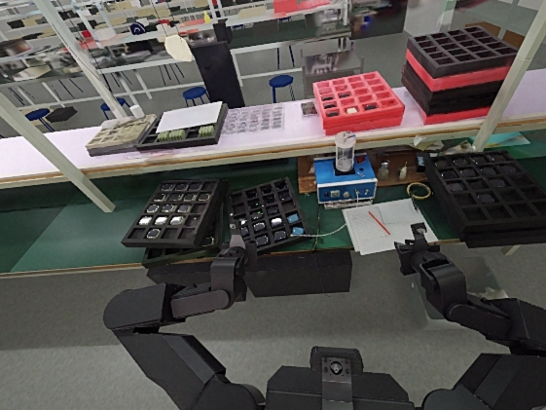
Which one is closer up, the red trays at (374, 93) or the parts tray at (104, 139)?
red trays
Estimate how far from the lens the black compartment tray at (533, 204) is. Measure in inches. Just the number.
28.1
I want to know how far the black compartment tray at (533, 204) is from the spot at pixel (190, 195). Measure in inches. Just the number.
50.5
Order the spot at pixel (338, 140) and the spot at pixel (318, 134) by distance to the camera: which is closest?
spot at pixel (338, 140)
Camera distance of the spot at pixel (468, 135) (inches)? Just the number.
34.8
